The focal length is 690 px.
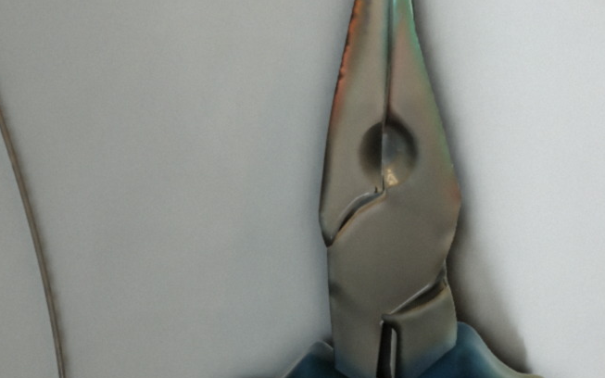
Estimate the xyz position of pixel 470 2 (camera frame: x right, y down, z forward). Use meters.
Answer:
(0.026, -0.028, 0.102)

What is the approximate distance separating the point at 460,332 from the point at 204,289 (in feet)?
0.133

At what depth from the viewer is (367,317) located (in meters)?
0.097

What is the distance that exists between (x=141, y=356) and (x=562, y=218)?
0.231ft

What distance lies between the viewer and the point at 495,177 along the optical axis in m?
0.105

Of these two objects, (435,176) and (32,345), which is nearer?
(435,176)

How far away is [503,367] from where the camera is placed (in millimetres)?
101

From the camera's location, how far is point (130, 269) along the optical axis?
0.112m

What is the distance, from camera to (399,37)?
3.64 inches

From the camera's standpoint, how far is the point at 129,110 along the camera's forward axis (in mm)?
109

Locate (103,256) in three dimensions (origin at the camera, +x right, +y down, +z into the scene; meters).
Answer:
(-0.031, 0.011, 0.112)

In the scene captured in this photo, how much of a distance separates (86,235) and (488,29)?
0.071 m

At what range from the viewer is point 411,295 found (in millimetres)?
96

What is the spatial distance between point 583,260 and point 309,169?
0.045 metres

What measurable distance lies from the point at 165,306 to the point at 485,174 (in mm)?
55

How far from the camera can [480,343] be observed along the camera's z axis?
10.0 cm

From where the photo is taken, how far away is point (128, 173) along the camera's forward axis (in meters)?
0.110

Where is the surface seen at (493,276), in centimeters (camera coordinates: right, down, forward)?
(3.0, 1.4, 10.7)

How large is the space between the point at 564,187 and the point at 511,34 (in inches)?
0.99
